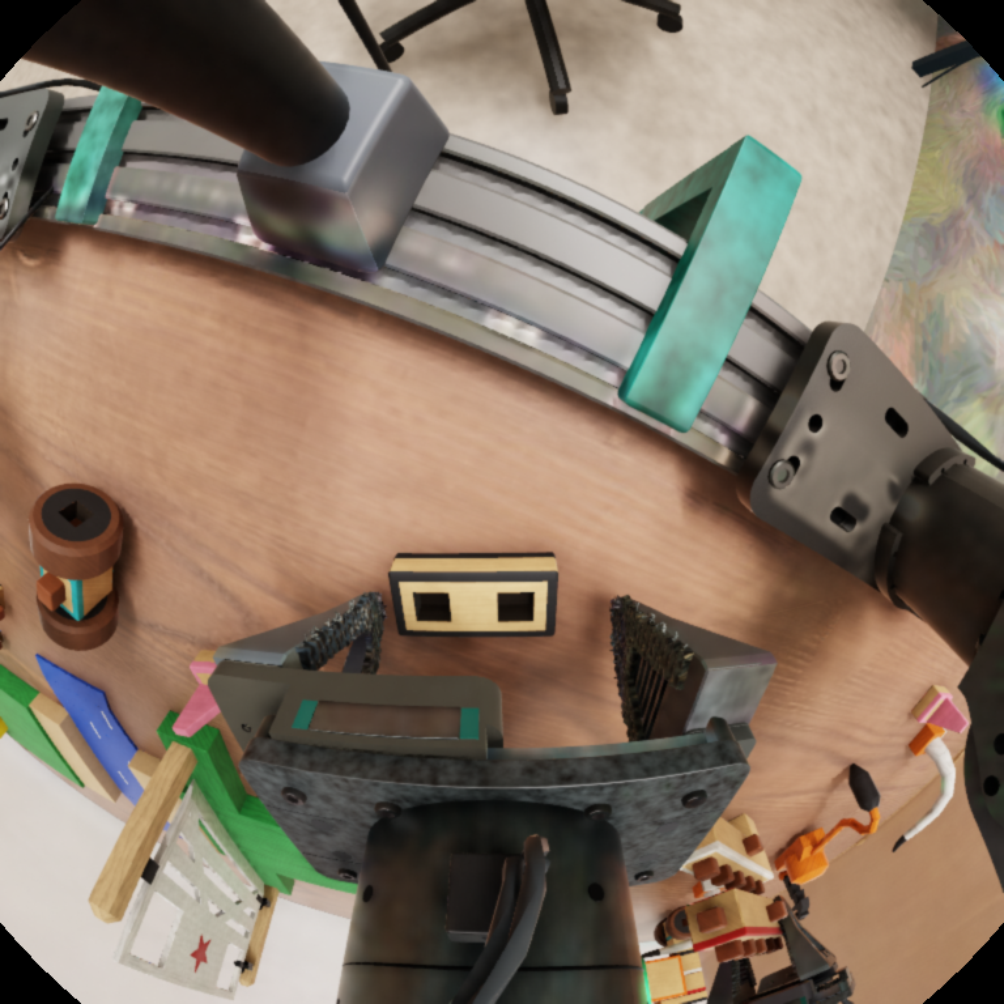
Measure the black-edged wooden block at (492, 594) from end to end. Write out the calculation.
Actual span: about 6.3 cm
Edges: (391, 594), (556, 594)
Apparent span = 556 - 391 = 165 px
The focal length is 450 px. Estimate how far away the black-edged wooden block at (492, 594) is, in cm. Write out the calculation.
Depth = focal length * actual span / apparent span = 450 * 6.3 / 165 = 17.2 cm
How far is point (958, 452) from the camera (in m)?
0.11
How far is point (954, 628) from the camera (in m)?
0.09
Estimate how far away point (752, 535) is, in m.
0.17
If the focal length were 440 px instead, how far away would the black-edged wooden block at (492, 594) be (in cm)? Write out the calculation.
Depth = focal length * actual span / apparent span = 440 * 6.3 / 165 = 16.8 cm
